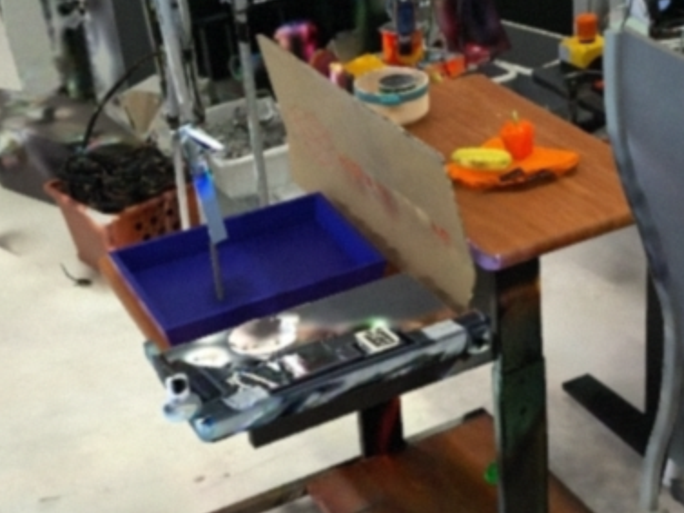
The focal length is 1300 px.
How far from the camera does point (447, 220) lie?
1734 millimetres

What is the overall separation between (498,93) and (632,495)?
31.44 inches

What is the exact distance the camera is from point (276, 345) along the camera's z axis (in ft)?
5.701

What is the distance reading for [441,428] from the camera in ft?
8.383

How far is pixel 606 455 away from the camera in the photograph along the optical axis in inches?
99.06

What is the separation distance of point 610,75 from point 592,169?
0.575 meters

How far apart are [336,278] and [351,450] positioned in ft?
2.714

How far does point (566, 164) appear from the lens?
75.56 inches

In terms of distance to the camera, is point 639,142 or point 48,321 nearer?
point 639,142

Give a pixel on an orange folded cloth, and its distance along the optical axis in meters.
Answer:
(545, 158), 1.927 meters

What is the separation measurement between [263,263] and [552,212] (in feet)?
1.536

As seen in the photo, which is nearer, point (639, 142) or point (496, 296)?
point (639, 142)

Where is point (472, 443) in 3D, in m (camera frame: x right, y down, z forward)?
(0.251, 0.359, 2.501)

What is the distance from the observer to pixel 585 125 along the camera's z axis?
7.238ft

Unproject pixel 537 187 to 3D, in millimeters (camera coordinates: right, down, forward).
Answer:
(287, -101, 1887)

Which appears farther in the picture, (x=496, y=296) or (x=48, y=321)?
(x=48, y=321)

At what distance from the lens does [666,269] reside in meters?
1.534

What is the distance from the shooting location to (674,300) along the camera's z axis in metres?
1.562
